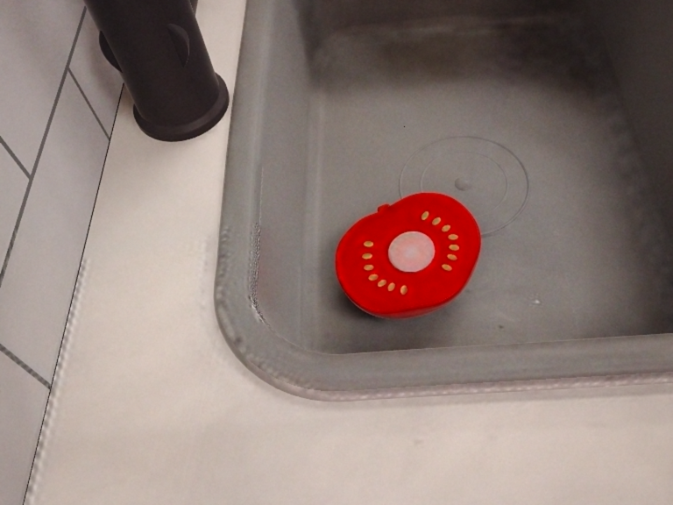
camera range to the spot at column 180, row 6 = 0.220 m
camera range to the red tomato at pixel column 380, row 253 = 0.262 m
camera range to the spot at column 617, row 8 = 0.319 m
camera range to the spot at column 256, row 129 = 0.246 m
camera range to the spot at column 611, row 105 = 0.321 m
